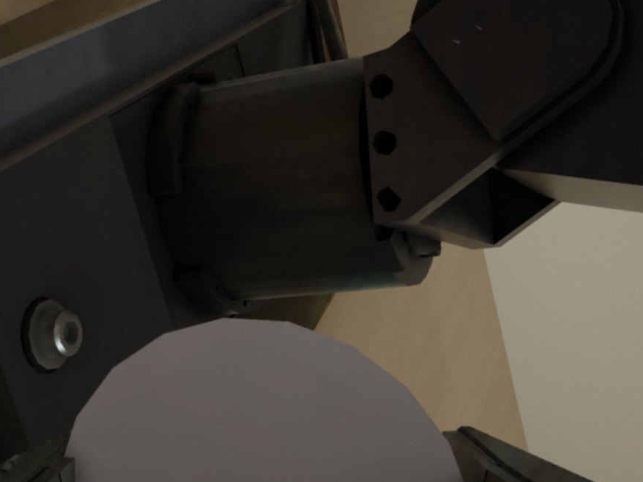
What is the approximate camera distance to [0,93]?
23.7 centimetres

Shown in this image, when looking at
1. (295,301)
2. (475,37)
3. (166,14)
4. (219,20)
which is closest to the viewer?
(475,37)

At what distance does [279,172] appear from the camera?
0.261 meters

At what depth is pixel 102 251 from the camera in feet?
0.821

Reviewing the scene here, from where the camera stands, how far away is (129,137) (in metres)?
0.267

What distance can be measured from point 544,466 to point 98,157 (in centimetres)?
19.1

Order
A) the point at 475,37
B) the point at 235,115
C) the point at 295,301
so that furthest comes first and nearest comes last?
the point at 295,301
the point at 235,115
the point at 475,37

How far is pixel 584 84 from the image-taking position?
224 millimetres

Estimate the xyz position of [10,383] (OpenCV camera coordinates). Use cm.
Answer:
(-6.4, 2.9, 21.6)

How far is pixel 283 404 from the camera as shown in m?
0.083

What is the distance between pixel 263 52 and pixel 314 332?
0.887 feet

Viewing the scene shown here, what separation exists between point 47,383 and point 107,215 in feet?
0.152

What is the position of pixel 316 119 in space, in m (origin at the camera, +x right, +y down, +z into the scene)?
(-0.001, -0.030, 0.260)

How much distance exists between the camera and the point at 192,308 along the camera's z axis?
0.289 m

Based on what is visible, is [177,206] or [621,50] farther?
[177,206]

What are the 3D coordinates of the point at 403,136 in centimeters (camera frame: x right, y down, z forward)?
(1.8, -2.3, 23.9)

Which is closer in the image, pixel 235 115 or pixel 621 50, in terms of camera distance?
pixel 621 50

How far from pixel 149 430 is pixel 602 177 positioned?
0.541 ft

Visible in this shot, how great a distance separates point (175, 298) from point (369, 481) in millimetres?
203

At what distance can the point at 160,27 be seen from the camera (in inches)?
12.06

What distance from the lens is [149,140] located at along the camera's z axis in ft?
0.900

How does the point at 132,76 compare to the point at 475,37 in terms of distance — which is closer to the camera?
the point at 475,37
